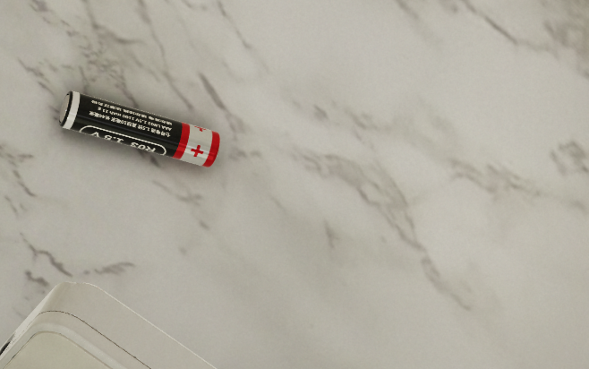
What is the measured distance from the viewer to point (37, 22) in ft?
1.584

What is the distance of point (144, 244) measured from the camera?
0.475 meters

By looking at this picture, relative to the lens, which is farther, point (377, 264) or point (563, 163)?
point (563, 163)

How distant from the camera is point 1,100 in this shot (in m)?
0.472

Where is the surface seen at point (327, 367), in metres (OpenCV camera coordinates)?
(0.009, 0.050, 0.485)

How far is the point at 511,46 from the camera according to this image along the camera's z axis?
0.542 metres

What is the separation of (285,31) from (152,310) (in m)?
0.095

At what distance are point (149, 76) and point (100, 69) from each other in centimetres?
1.4

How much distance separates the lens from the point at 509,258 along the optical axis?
518 millimetres

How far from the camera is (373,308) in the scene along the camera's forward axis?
496 mm

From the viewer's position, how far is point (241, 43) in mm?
505

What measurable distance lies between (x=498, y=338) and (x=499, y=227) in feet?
0.111

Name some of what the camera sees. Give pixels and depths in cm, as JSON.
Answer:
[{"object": "dark battery", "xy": [127, 121], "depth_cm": 47.3}]

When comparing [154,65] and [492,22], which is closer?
[154,65]

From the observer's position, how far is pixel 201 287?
478mm

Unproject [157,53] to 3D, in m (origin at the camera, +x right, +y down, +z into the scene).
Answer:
(-0.038, -0.037, 0.494)

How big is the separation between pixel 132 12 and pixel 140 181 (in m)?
0.050
